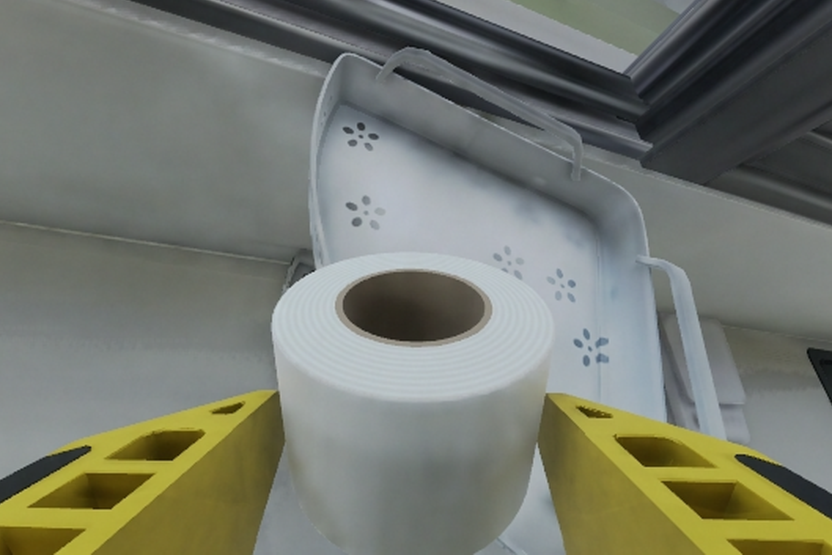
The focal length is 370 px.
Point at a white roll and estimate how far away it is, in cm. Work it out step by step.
Position in the image: (431, 357)
Edges: (281, 403), (544, 403)
Size in pixels = 544 - 281 = 263 px
Real size ≈ 5.1 cm
Distance = focal length · real size / size in pixels = 370 · 5.1 / 263 = 7.2 cm
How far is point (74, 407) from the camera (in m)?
0.351
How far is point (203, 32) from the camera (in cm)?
22.0
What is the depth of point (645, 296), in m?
0.220
